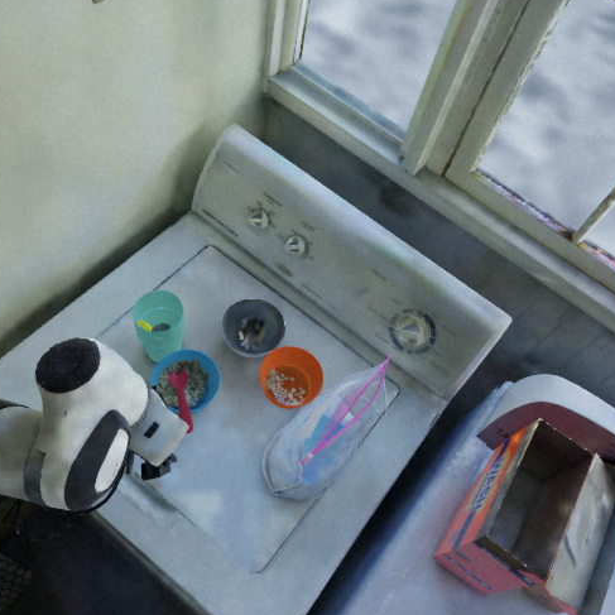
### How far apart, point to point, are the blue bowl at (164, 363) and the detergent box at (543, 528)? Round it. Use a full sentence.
The actual distance between the blue bowl at (164, 363) and the detergent box at (543, 528) is close to 70 centimeters.

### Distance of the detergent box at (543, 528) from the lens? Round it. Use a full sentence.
The camera is separated from the detergent box at (543, 528) by 95 centimeters.

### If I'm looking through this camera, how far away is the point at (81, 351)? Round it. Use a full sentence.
The range from the camera to the point at (81, 351) is 65 centimeters.

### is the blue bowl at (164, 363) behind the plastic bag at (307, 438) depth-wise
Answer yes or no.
Yes

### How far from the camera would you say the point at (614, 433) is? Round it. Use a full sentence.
The point at (614, 433) sits 103 centimeters from the camera.

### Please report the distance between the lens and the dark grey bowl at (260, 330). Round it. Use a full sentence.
Seen from the camera, the dark grey bowl at (260, 330) lies at a depth of 119 centimeters.

